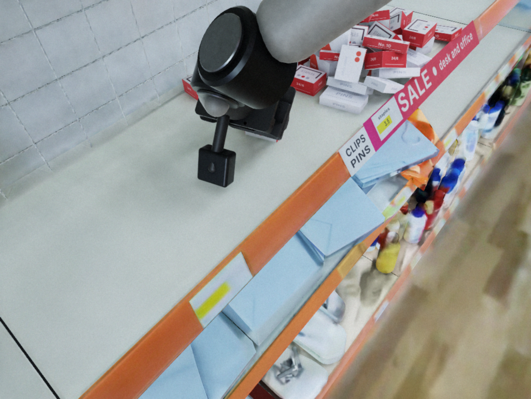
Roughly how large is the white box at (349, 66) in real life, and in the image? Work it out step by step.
Real size ≈ 5.2 cm
Edges: (346, 81), (354, 46)
Size in the image = √((354 - 346)² + (81 - 46)²) = 36 px
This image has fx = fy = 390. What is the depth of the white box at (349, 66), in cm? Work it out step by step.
Depth = focal length · real size / size in the image = 390 · 5.2 / 36 = 56.3 cm
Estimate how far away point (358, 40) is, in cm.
65.2
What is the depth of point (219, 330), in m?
0.768
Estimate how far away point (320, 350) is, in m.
1.229
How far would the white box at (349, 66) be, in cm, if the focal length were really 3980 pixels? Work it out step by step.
Depth = focal length · real size / size in the image = 3980 · 5.2 / 36 = 574.9 cm
